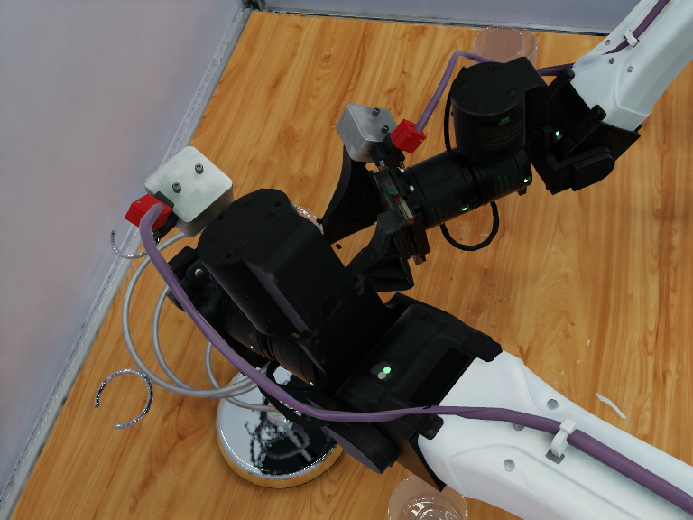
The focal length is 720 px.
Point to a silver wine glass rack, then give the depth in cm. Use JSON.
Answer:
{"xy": [263, 451], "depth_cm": 74.2}

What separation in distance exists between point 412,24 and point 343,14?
154 millimetres

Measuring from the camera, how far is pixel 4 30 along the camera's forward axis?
70.5 cm

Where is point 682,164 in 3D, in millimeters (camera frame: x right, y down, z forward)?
(416, -118, 888)

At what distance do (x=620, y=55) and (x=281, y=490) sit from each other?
0.522 metres

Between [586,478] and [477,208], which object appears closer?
[586,478]

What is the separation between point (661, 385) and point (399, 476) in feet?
0.949

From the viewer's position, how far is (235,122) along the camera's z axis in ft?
3.383

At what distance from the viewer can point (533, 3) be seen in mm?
1086

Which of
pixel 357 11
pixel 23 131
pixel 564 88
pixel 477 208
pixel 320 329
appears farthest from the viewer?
pixel 357 11

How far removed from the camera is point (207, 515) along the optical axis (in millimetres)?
741

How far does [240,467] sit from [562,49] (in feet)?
2.350

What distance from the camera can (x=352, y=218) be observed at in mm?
672

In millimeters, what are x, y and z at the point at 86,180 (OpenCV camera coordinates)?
(-314, -96, 866)

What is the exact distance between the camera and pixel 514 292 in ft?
2.713

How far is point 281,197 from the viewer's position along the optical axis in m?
0.381

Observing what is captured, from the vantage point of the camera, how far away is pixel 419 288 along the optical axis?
84.7 centimetres

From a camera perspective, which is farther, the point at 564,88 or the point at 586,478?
the point at 564,88
